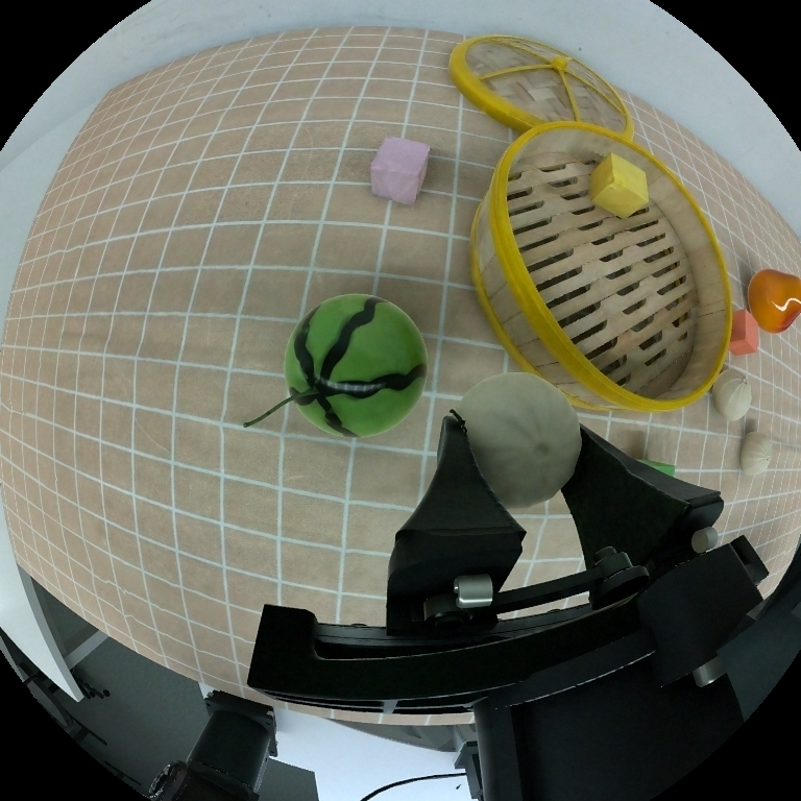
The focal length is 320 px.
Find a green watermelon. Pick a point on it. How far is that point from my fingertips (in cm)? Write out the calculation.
Where the fingertips would meet: at (508, 434), depth ≈ 12.3 cm
Green watermelon: at (370, 369), depth ≈ 13.6 cm
Forward = object depth − fingertip depth = 13.6 − 12.3 = 1.3 cm
Right of the fingertips ≈ -5.5 cm
Down from the fingertips ≈ -2.6 cm
Total distance = √(forward² + right² + down²) = √(1.3² + (-5.5)² + (-2.6)²) = 6.2 cm
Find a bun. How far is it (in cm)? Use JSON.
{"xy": [530, 429], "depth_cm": 9.3}
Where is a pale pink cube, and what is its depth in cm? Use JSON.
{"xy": [397, 173], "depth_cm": 18.0}
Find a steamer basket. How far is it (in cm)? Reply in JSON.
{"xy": [584, 144], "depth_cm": 17.4}
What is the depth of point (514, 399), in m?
0.098
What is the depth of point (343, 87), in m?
0.211
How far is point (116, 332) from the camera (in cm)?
20.5
